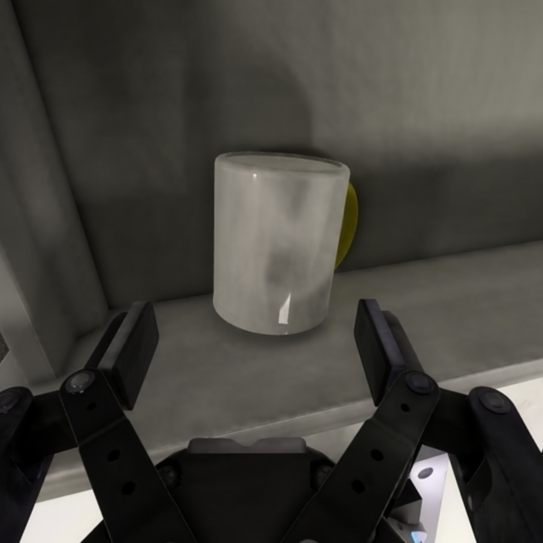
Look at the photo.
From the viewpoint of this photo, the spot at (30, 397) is 0.096 m away.
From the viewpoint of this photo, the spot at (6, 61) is 0.165 m away.
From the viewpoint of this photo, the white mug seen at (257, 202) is 0.173 m away.
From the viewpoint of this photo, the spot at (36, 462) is 0.099 m away.
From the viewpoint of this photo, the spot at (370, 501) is 0.070 m away.
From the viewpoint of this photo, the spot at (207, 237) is 0.254 m away.
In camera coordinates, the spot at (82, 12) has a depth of 0.181 m.
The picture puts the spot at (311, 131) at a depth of 0.237 m.
